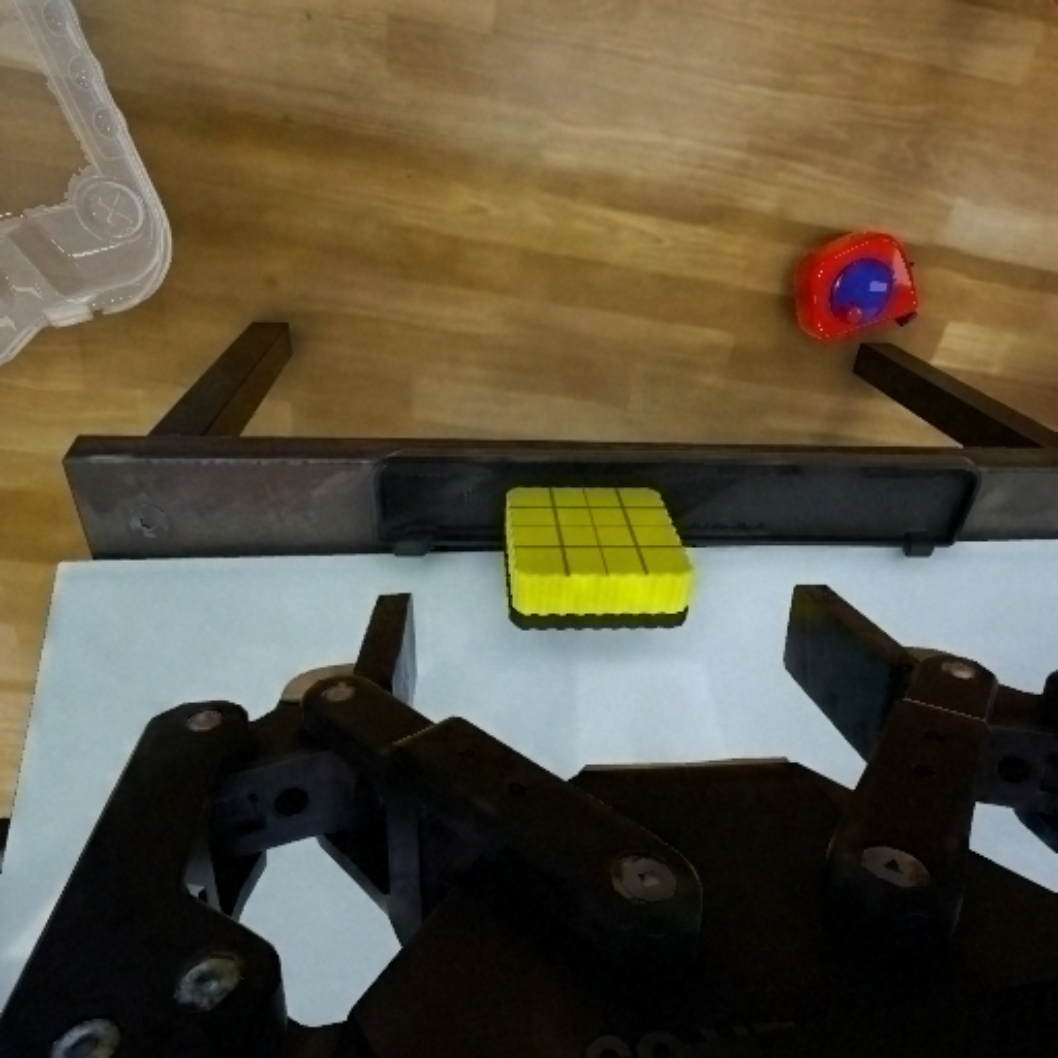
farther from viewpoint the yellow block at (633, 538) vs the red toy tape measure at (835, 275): red toy tape measure
